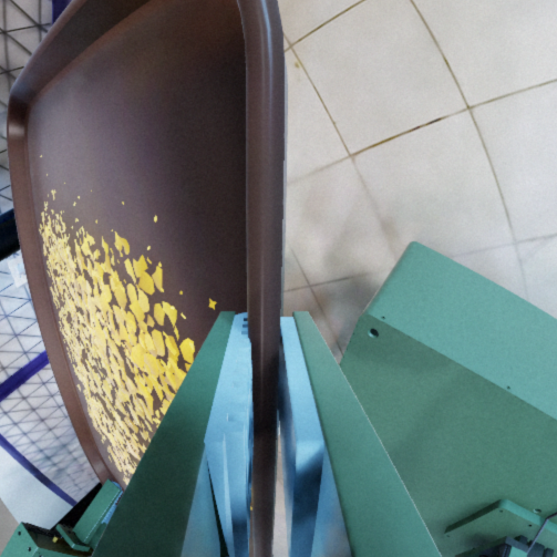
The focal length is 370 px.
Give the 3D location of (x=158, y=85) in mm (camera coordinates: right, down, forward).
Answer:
(-33, -55, 90)

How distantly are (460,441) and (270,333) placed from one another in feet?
1.401

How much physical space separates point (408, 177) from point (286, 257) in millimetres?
301

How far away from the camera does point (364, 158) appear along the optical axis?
0.533 meters

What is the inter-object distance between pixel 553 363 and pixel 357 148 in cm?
40.8

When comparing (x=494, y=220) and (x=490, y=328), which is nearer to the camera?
(x=490, y=328)

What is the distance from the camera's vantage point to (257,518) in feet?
0.272

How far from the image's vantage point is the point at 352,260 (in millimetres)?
641

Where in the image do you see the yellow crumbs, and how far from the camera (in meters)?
[133,442], 0.187 meters

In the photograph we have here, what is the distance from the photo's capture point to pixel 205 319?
10.2cm

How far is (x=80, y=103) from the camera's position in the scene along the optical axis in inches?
5.26

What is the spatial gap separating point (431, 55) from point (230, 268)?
1.572 feet

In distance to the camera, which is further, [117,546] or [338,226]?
[338,226]

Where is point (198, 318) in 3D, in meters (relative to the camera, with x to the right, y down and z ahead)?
(-0.023, 0.012, 0.105)

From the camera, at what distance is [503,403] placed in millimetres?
317

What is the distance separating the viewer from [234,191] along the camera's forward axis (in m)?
0.080

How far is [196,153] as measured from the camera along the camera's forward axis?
0.282 feet

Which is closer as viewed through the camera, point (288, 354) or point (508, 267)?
point (288, 354)
